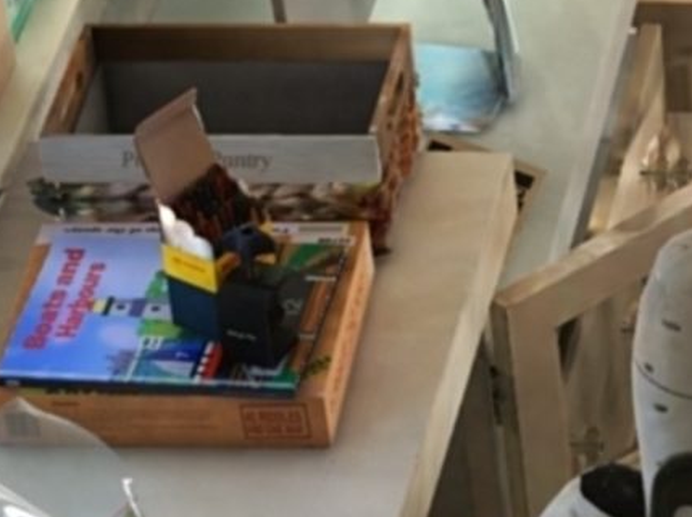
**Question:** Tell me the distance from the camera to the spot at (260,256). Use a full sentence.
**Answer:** The distance between the camera and the spot at (260,256) comes out to 14.7 feet.

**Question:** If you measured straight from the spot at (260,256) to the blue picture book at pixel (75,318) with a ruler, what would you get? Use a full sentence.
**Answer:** The distance separating the spot at (260,256) and the blue picture book at pixel (75,318) is roughly 0.6 feet.

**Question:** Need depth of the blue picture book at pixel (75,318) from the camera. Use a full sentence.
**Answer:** The blue picture book at pixel (75,318) appears at a camera distance of 14.8 feet.

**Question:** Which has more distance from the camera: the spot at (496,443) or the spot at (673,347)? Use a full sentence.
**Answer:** Of the spot at (673,347) and the spot at (496,443), the one sitting further away is the spot at (496,443).

